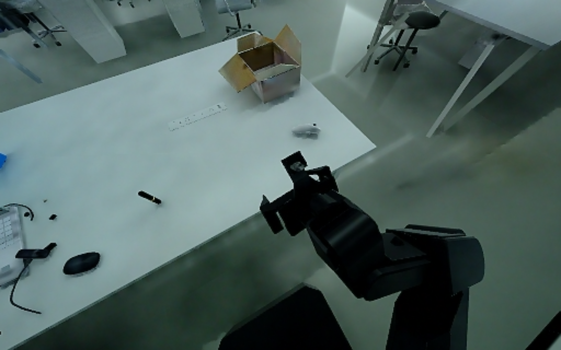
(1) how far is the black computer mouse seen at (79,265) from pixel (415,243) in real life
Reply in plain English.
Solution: A string stretched from pixel (415,243) to the black computer mouse seen at (79,265) would measure 92.5 cm.
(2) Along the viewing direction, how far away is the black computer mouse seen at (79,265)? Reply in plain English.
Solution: The z-distance from the camera to the black computer mouse seen at (79,265) is 54.8 cm.
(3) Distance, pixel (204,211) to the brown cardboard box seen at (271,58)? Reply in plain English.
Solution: The distance from pixel (204,211) to the brown cardboard box seen at (271,58) is 92.8 cm.
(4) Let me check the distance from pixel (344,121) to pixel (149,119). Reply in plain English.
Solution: The distance separating pixel (344,121) and pixel (149,119) is roughly 96.8 cm.
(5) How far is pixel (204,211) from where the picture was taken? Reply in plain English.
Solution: The z-distance from the camera to pixel (204,211) is 63.9 cm.
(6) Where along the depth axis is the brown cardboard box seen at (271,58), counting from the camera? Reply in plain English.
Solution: The brown cardboard box seen at (271,58) is at a depth of 100.8 cm.
